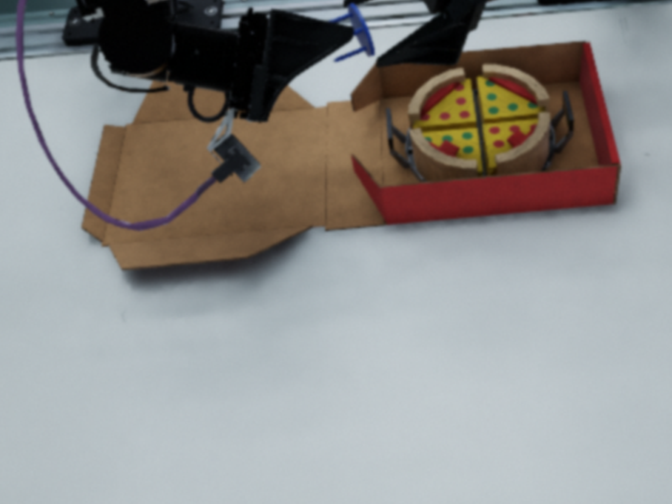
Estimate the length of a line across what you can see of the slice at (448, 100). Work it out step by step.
Actual size ≈ 7.6 cm
Edge pixels: (408, 106), (472, 97)
Size in the image = √((472 − 408)² + (106 − 97)²) = 65 px
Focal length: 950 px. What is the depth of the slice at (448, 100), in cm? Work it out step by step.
Depth = focal length × actual size ÷ size in the image = 950 × 7.6 ÷ 65 = 111.1 cm
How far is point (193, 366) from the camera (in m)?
0.917
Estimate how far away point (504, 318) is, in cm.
93.9
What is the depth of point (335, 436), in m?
0.865
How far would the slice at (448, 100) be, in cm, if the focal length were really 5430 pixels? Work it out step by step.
Depth = focal length × actual size ÷ size in the image = 5430 × 7.6 ÷ 65 = 634.9 cm
